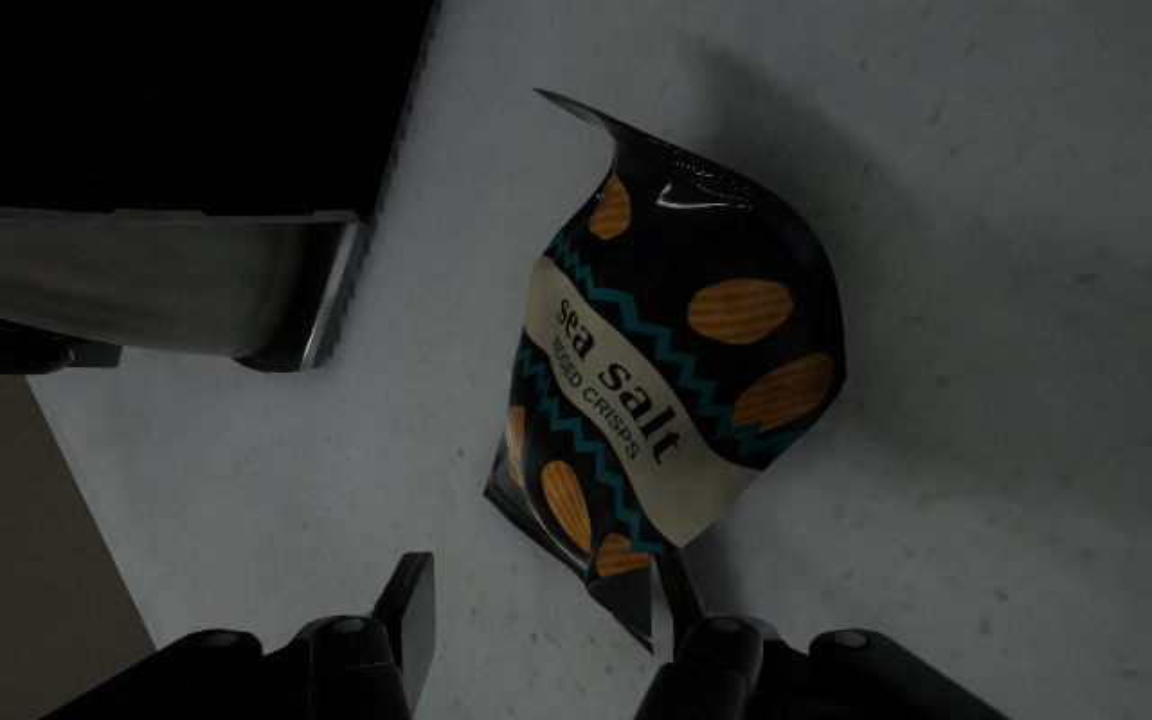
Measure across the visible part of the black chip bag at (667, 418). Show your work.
Real size ≈ 13.1 cm
Endpoints: (639, 642), (700, 155)
Apparent size = √((700 - 639)² + (642 - 155)²) = 491 px
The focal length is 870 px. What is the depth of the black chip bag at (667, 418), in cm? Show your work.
Distance from the camera = focal length × real size / apparent size = 870 × 13.1 / 491 = 23.2 cm
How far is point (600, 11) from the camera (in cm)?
30.9
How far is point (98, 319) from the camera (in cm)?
39.9
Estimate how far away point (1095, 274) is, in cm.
19.5
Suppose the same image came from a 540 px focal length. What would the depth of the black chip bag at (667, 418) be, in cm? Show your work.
Distance from the camera = focal length × real size / apparent size = 540 × 13.1 / 491 = 14.4 cm
